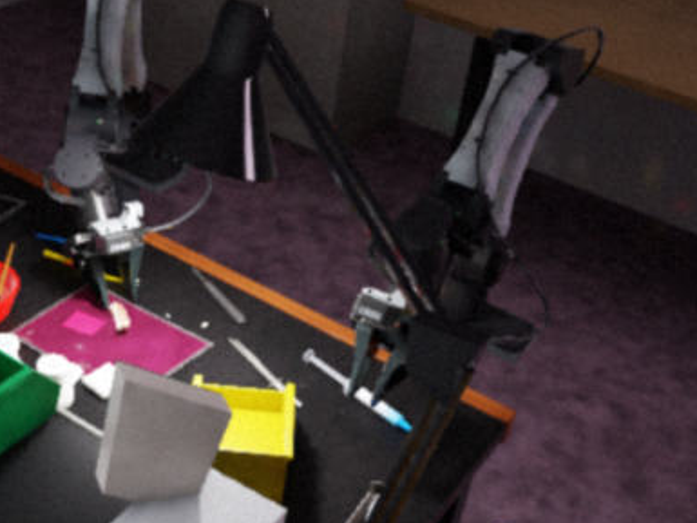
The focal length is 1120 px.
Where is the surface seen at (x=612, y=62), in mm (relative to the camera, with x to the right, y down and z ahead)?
(598, -452, 2579)

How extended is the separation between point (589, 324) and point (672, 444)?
1.455ft

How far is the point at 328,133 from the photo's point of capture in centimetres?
105.5

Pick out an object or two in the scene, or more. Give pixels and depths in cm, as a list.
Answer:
- grey box [176,449]: 86.8 cm

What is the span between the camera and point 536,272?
316.1 centimetres

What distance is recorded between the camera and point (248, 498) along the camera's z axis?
926 mm

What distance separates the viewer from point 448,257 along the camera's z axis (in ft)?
4.367

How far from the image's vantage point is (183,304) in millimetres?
1538

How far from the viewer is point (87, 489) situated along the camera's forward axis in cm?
100.7

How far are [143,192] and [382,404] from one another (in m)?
1.955

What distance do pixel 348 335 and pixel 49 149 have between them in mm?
2072

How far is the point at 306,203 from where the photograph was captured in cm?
329.1

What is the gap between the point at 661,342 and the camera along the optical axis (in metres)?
2.970

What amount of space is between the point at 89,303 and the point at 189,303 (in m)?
0.136

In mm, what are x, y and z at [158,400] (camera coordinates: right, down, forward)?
(-140, 103, 824)

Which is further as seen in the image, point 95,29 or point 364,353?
point 95,29

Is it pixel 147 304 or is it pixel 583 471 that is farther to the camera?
pixel 583 471

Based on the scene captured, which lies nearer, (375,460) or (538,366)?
(375,460)
